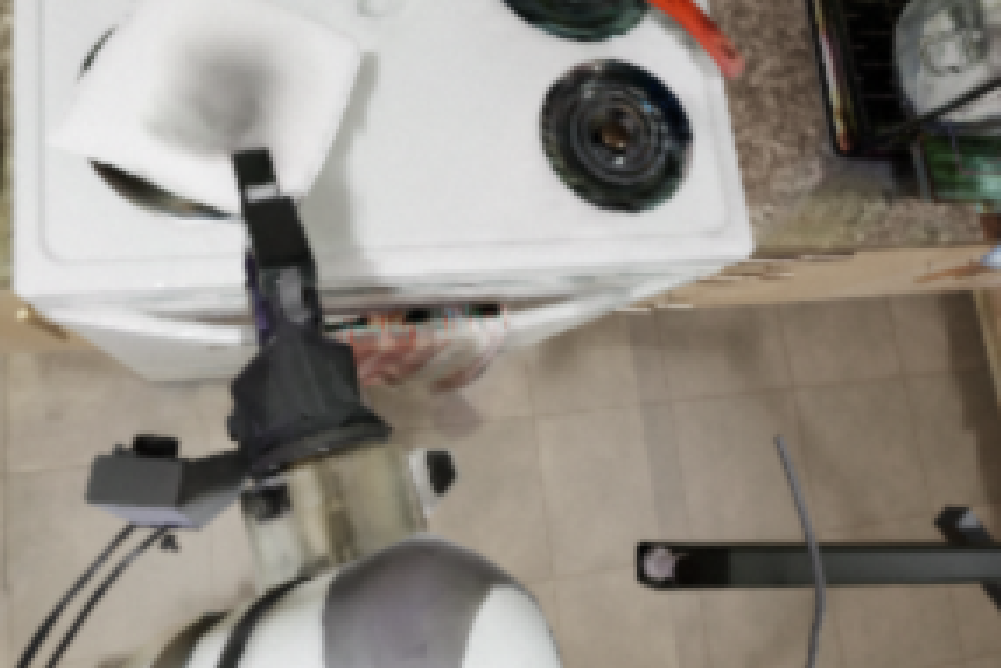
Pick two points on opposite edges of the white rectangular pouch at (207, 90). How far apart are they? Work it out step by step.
Physical size ≈ 14.4 cm
Edges: (101, 48), (331, 140)
Size in the image = √((331 − 101)² + (140 − 48)²) = 248 px
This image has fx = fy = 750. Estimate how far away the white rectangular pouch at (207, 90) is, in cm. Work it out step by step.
Distance from the camera = focal length × physical size / size in the image = 750 × 14.4 / 248 = 43.5 cm
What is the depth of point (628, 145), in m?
0.880
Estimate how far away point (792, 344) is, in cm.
191.8
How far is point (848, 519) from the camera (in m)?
1.855
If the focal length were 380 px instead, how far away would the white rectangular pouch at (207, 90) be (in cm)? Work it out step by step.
Distance from the camera = focal length × physical size / size in the image = 380 × 14.4 / 248 = 22.1 cm
